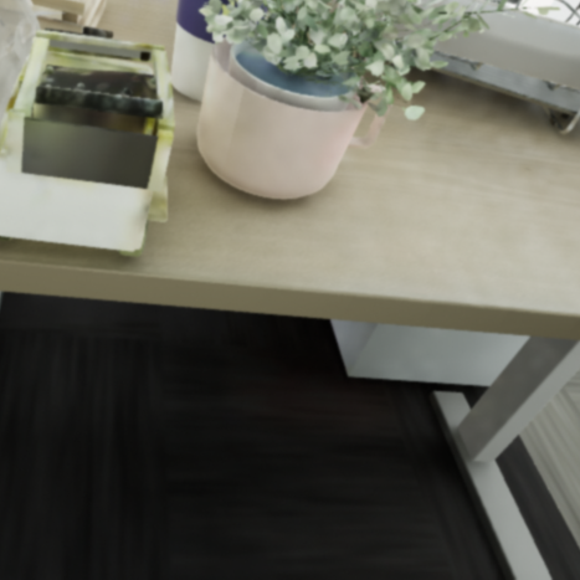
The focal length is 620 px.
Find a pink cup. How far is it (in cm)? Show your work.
Location: (230, 138)
Edges: (202, 100), (341, 157)
Apparent span = sqrt((341 - 202)^2 + (157 - 100)^2) = 150 px
Real span: about 11.5 cm
Depth = focal length * real span / apparent span = 620 * 11.5 / 150 = 47.5 cm
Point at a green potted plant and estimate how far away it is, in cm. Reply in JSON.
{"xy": [290, 71], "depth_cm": 47.2}
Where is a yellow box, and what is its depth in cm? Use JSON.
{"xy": [58, 143], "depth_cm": 32.5}
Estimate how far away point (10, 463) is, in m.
1.067
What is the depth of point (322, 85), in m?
0.470
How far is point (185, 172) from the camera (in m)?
0.492
